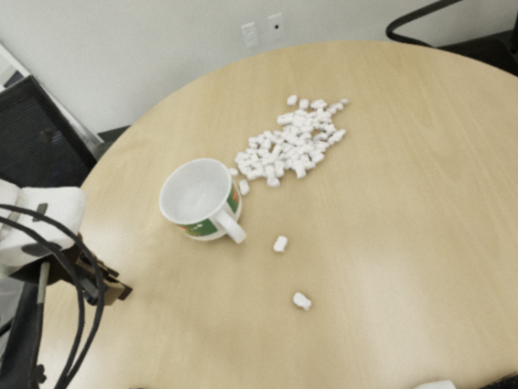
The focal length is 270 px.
Could a parallel gripper set to 5.2 cm close around the white mug at (201, 198)?
no
How far from the camera would you say the white mug at (201, 198) is (centimeters)?
roughly 50.1 cm
